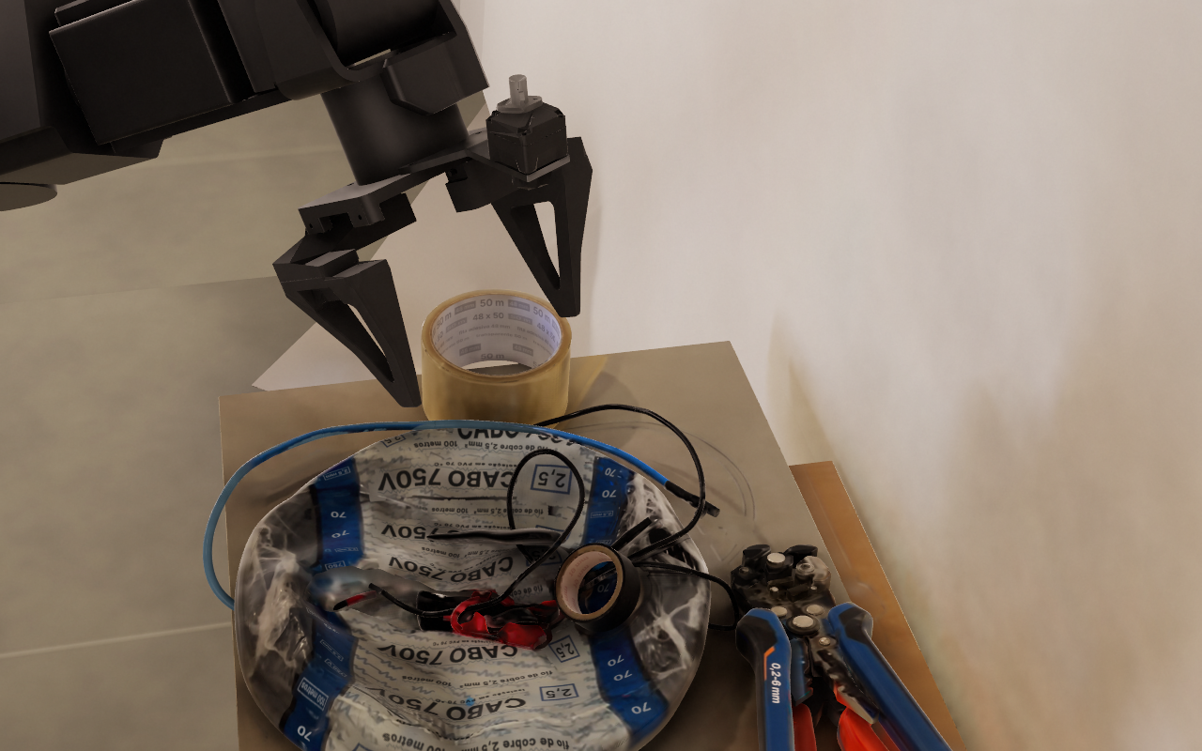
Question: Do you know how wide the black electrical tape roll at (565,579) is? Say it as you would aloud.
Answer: forty-three millimetres

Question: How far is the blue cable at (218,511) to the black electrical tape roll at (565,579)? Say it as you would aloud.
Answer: one hundred eighty-five millimetres

